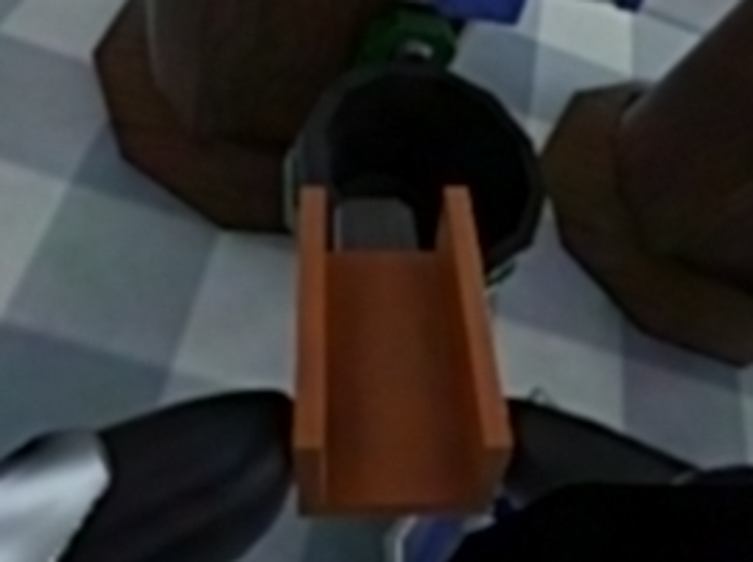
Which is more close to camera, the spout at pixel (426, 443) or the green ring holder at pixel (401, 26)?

the spout

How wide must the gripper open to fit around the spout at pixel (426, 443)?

2.2 cm

